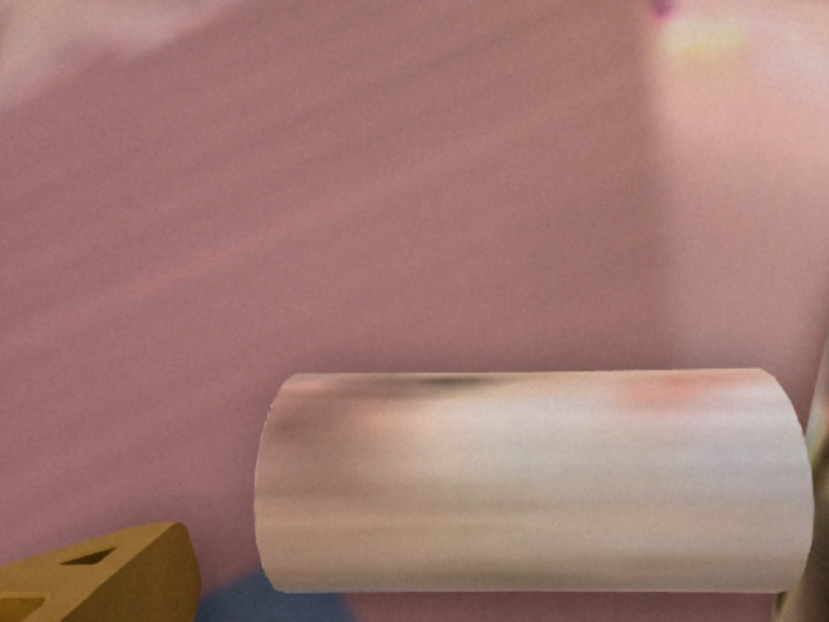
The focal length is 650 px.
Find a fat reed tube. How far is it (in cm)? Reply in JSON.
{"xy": [626, 445], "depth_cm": 7.8}
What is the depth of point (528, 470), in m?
0.077
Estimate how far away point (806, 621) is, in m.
0.095
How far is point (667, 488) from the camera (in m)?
0.076
